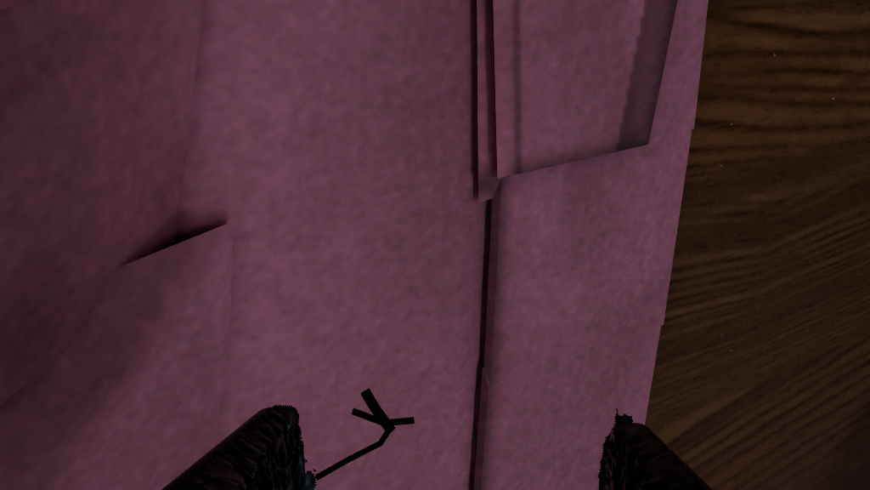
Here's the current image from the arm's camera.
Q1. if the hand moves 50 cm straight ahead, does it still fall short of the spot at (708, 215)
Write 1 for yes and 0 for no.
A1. 0

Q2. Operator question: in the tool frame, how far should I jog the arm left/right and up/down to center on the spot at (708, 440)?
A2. right by 10.6 cm, down by 18.4 cm

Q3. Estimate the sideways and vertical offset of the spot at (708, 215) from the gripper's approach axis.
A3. right by 8.8 cm, down by 7.2 cm

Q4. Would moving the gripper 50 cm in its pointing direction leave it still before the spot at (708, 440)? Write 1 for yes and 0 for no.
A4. 0

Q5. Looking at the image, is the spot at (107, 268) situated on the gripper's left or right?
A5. left

